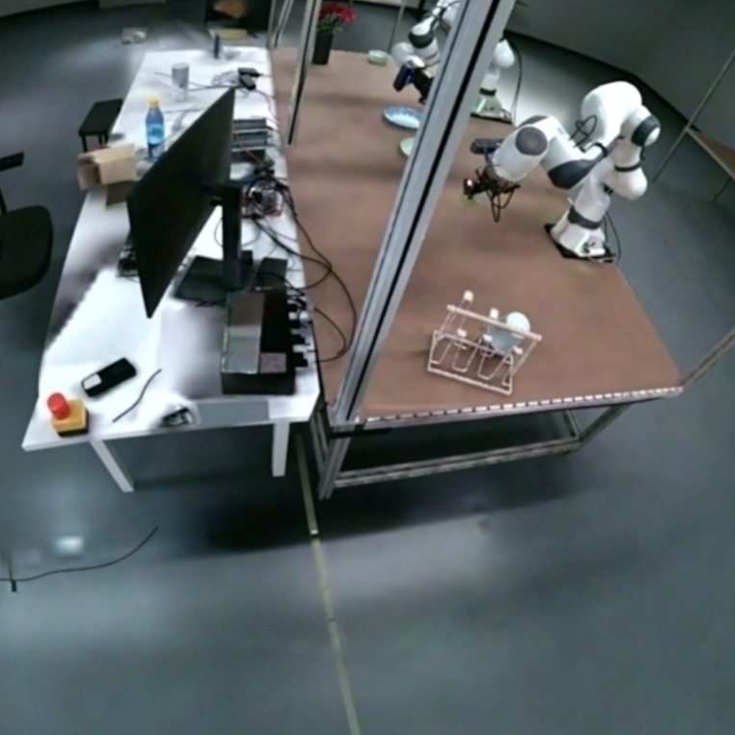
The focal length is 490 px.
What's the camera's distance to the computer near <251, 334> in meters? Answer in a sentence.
It's 1.07 metres away.

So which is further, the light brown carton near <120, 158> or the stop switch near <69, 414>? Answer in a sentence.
The light brown carton, it's more distant.

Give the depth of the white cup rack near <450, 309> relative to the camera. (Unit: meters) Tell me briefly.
1.11 metres from the camera.

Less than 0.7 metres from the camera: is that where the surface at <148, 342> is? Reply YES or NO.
NO

